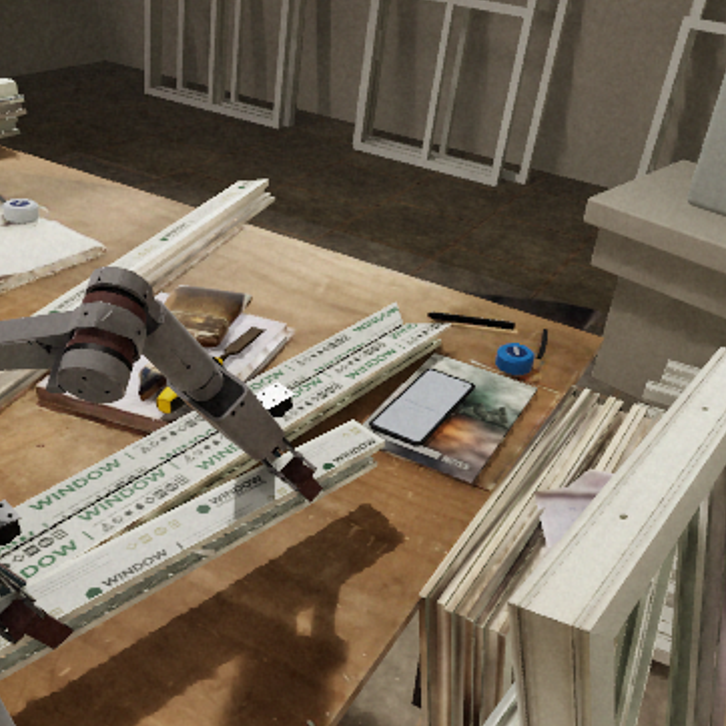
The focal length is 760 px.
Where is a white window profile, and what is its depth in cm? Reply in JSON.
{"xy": [73, 582], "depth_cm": 67.5}
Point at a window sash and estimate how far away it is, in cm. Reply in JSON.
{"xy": [460, 712], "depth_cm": 90.9}
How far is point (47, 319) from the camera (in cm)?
54.9
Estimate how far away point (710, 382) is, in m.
0.808
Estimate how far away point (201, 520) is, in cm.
75.3
